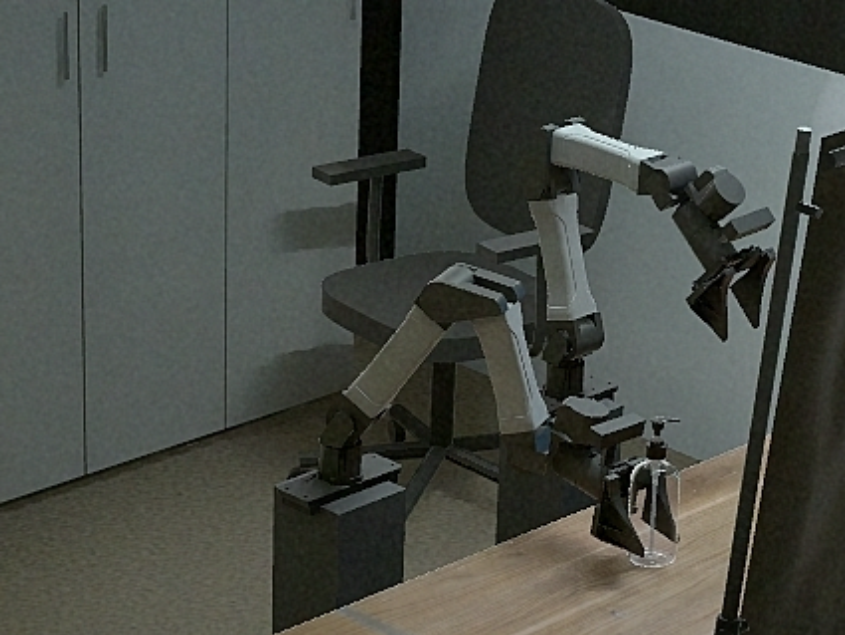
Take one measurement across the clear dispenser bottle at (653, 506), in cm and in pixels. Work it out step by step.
Actual size ≈ 15.5 cm
Edges: (650, 567), (656, 460)
Apparent size = √((656 − 650)² + (567 − 460)²) = 107 px
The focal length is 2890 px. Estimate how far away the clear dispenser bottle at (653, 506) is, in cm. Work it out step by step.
Depth = focal length × actual size / apparent size = 2890 × 15.5 / 107 = 418.6 cm
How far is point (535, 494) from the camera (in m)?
4.690
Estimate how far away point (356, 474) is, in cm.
431.1
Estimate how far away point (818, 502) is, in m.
3.308
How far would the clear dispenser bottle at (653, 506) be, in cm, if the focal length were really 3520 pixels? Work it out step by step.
Depth = focal length × actual size / apparent size = 3520 × 15.5 / 107 = 509.9 cm
